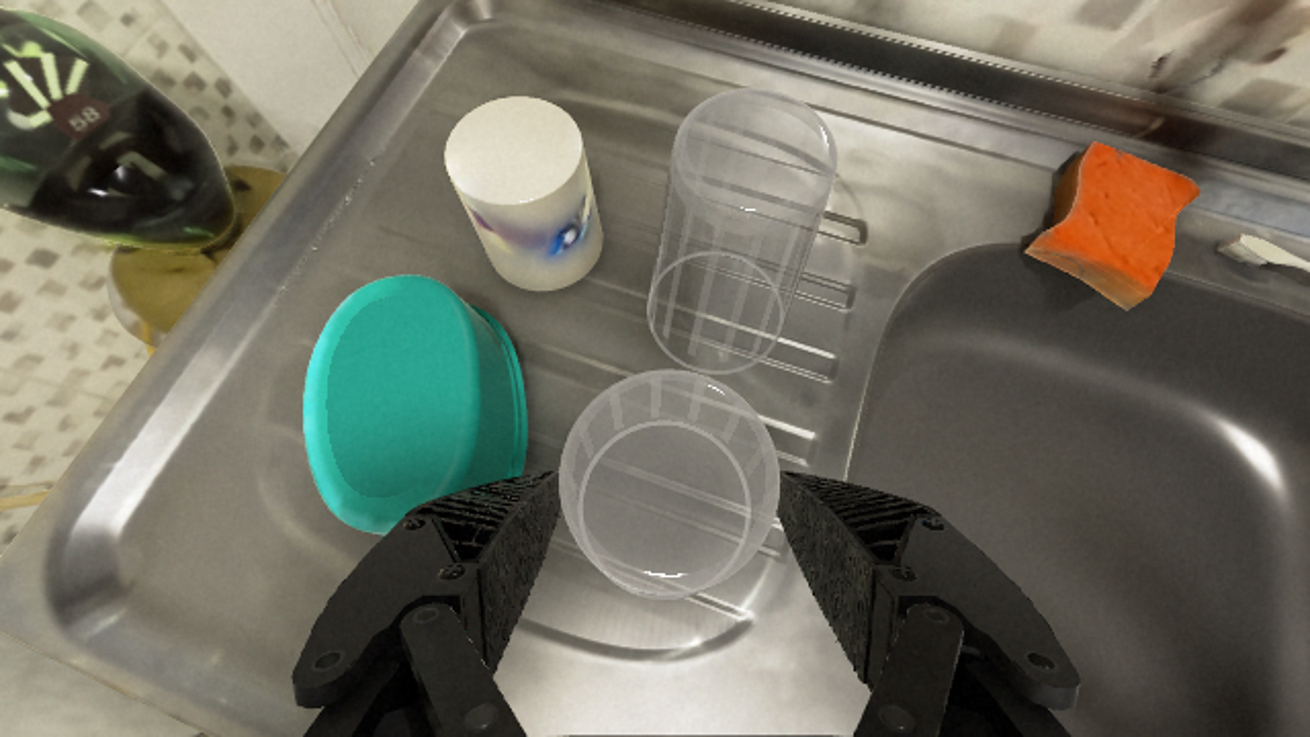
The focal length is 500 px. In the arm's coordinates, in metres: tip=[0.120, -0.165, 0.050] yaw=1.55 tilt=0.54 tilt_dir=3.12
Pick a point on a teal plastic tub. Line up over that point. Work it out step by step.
Teal plastic tub: at (418, 402)
Where the gripper would land: (662, 505)
Gap right in the picture ≈ -0.115 m
Gap up in the picture ≈ 0.042 m
Picture right, in the arm's axes = (cos(yaw), sin(yaw)) = (cos(1.55), sin(1.55)) = (0.021, 1.000)
Picture up, in the arm's axes = (-sin(yaw), cos(yaw)) = (-1.000, 0.021)
Move = gap right * picture right + gap up * picture up = -0.115 * (0.021, 1.000) + 0.042 * (-1.000, 0.021) = (-0.044, -0.114) m
Target = tip + move = (0.120, -0.165) + (-0.044, -0.114) = (0.076, -0.279) m
Length of the move = sqrt((-0.044)^2 + (-0.114)^2) = 0.122 m
Lined up already (within 0.02 m)? 0.122 >= 0.02, so no
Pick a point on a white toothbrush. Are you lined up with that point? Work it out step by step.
White toothbrush: at (1247, 250)
Where the gripper would land: (662, 505)
Gap right in the picture ≈ 0.383 m
Gap up in the picture ≈ 0.159 m
Picture right, in the arm's axes = (cos(yaw), sin(yaw)) = (cos(1.55), sin(1.55)) = (0.021, 1.000)
Picture up, in the arm's axes = (-sin(yaw), cos(yaw)) = (-1.000, 0.021)
Move = gap right * picture right + gap up * picture up = 0.383 * (0.021, 1.000) + 0.159 * (-1.000, 0.021) = (-0.151, 0.386) m
Target = tip + move = (0.120, -0.165) + (-0.151, 0.386) = (-0.031, 0.221) m
Length of the move = sqrt((-0.151)^2 + 0.386^2) = 0.414 m
Lined up (within 0.02 m)? 0.414 >= 0.02, so no
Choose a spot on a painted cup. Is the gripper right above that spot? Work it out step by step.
Painted cup: at (488, 150)
Where the gripper would land: (662, 505)
Gap right in the picture ≈ -0.091 m
Gap up in the picture ≈ 0.172 m
Picture right, in the arm's axes = (cos(yaw), sin(yaw)) = (cos(1.55), sin(1.55)) = (0.021, 1.000)
Picture up, in the arm's axes = (-sin(yaw), cos(yaw)) = (-1.000, 0.021)
Move = gap right * picture right + gap up * picture up = -0.091 * (0.021, 1.000) + 0.172 * (-1.000, 0.021) = (-0.174, -0.087) m
Target = tip + move = (0.120, -0.165) + (-0.174, -0.087) = (-0.054, -0.252) m
Length of the move = sqrt((-0.174)^2 + (-0.087)^2) = 0.195 m
Lined up (within 0.02 m)? 0.195 >= 0.02, so no
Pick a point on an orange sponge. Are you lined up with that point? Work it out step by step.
Orange sponge: at (1126, 203)
Where the gripper would land: (662, 505)
Gap right in the picture ≈ 0.301 m
Gap up in the picture ≈ 0.186 m
Picture right, in the arm's axes = (cos(yaw), sin(yaw)) = (cos(1.55), sin(1.55)) = (0.021, 1.000)
Picture up, in the arm's axes = (-sin(yaw), cos(yaw)) = (-1.000, 0.021)
Move = gap right * picture right + gap up * picture up = 0.301 * (0.021, 1.000) + 0.186 * (-1.000, 0.021) = (-0.180, 0.305) m
Target = tip + move = (0.120, -0.165) + (-0.180, 0.305) = (-0.060, 0.140) m
Length of the move = sqrt((-0.180)^2 + 0.305^2) = 0.354 m
Lined up (within 0.02 m)? 0.354 >= 0.02, so no
